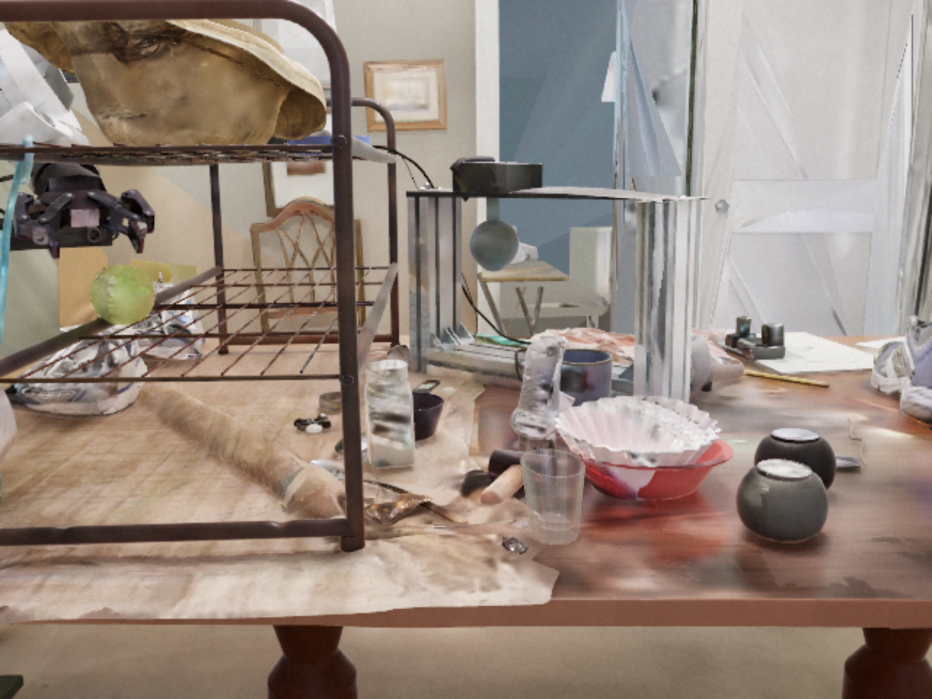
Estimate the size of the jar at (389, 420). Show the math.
Real size ≈ 10.7 cm
Opposite edges: (386, 359), (392, 467)
Size in the image = √((392 - 386)² + (467 - 359)²) = 108 px
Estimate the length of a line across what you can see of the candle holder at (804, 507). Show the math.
Real size ≈ 4.7 cm
Opposite edges: (778, 541), (784, 482)
Size in the image = √((784 - 778)² + (541 - 482)²) = 59 px
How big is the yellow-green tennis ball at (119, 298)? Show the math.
Real size ≈ 6.2 cm
Opposite edges: (108, 321), (135, 268)
Size in the image = √((135 - 108)² + (321 - 268)²) = 59 px
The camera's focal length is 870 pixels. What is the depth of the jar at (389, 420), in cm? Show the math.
Depth = focal length × real size / size in the image = 870 × 10.7 / 108 = 86.2 cm
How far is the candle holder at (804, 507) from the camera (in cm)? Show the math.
Depth = focal length × real size / size in the image = 870 × 4.7 / 59 = 69.3 cm
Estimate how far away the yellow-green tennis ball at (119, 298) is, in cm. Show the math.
Depth = focal length × real size / size in the image = 870 × 6.2 / 59 = 91.4 cm
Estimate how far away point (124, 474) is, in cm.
86.2
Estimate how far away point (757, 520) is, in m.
0.68
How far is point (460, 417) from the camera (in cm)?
104.7
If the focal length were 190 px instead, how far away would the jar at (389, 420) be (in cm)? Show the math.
Depth = focal length × real size / size in the image = 190 × 10.7 / 108 = 18.8 cm
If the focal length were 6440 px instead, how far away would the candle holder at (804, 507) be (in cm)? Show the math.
Depth = focal length × real size / size in the image = 6440 × 4.7 / 59 = 513.0 cm
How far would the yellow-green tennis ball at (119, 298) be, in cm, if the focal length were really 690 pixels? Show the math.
Depth = focal length × real size / size in the image = 690 × 6.2 / 59 = 72.5 cm
